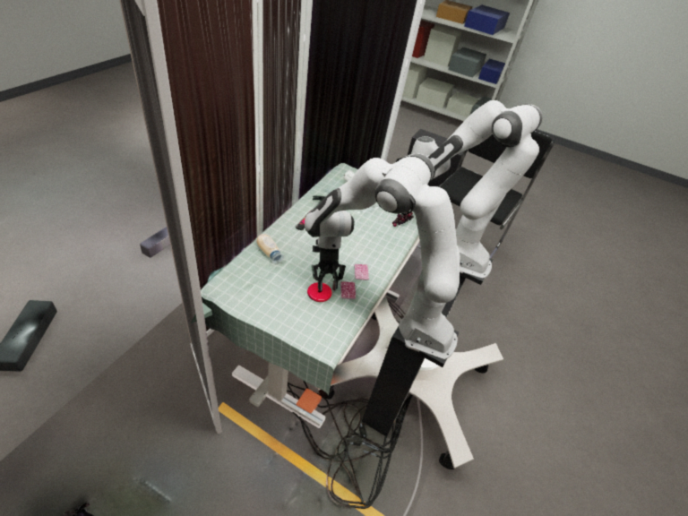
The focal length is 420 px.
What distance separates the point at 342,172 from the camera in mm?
2356

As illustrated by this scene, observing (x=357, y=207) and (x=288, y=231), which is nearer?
(x=357, y=207)

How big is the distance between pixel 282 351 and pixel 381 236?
74.3 centimetres

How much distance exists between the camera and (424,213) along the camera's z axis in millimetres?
1196

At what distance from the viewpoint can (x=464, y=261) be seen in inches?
73.03

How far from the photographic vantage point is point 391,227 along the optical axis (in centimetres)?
205.8

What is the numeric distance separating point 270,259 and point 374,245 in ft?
1.587

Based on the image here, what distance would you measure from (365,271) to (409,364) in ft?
1.395

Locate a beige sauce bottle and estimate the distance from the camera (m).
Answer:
[265, 240], 1.804 m

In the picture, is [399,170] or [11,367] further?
[11,367]

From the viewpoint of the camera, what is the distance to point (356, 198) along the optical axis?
1.320m

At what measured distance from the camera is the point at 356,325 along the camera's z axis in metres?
1.603

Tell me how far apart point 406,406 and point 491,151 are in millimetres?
1799

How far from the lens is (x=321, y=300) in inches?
64.98

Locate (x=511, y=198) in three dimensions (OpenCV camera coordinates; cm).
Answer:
(112.3, -40.1, 283.3)

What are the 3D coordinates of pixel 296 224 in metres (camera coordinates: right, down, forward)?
(-0.225, -0.158, 1.982)

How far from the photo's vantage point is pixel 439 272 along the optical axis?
1.275 m

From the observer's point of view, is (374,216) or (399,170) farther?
(374,216)
